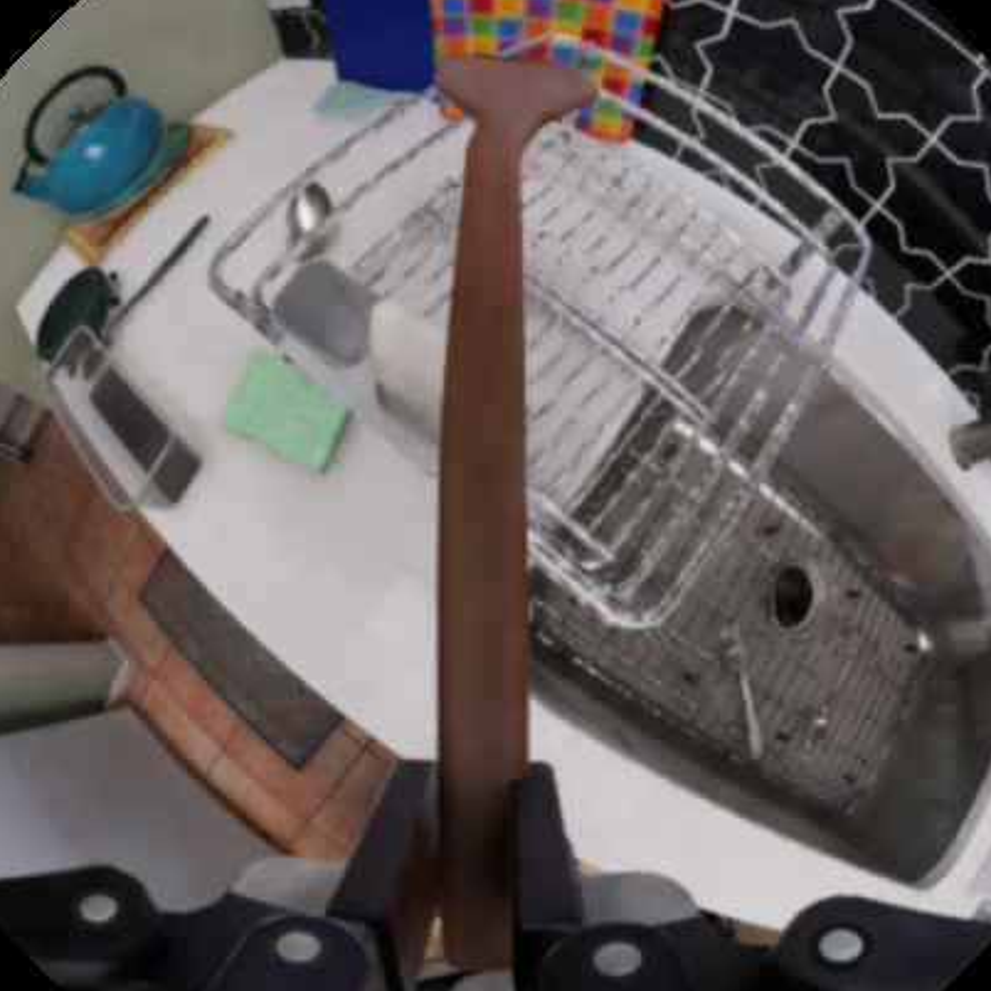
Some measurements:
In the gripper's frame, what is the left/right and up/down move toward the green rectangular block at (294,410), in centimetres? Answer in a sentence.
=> It needs 15.3 cm to the left and 14.4 cm up.
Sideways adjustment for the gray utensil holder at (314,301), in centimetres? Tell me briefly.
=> 10.9 cm to the left, roughly.
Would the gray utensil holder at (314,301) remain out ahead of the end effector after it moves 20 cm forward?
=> No.
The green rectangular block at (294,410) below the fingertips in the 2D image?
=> No.
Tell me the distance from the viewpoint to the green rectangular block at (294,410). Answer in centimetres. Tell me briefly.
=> Estimated at 31.0 cm.
